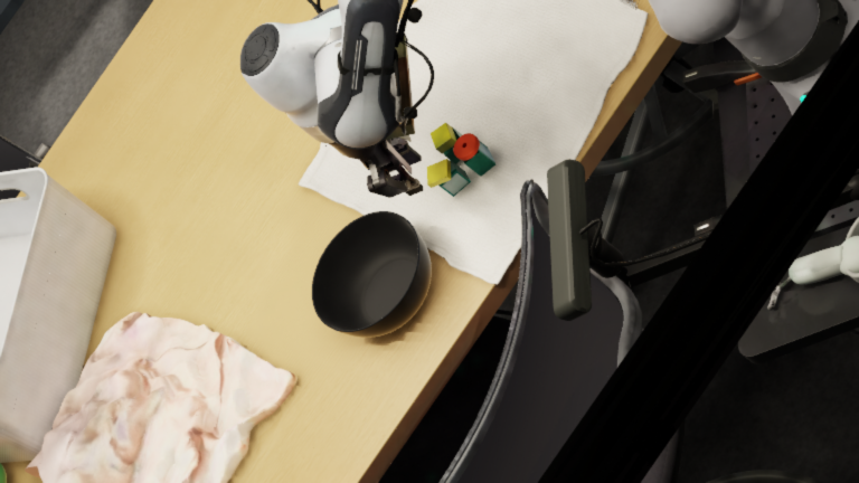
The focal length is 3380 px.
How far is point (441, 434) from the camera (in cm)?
455.6
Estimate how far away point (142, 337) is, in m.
4.62
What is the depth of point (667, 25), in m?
3.90
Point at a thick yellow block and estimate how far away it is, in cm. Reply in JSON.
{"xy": [443, 132], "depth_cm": 441.7}
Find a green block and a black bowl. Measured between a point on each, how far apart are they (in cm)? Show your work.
Green block: pixel (483, 162), depth: about 438.3 cm
Black bowl: pixel (355, 275), depth: about 444.2 cm
Difference in the image plane: about 22.3 cm
Depth difference = 444.2 - 438.3 = 5.9 cm
Distance = sqrt(difference in the image plane^2 + depth difference^2) = sqrt(22.3^2 + 5.9^2) = 23.1 cm
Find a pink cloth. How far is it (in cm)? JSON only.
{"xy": [196, 413], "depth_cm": 446.2}
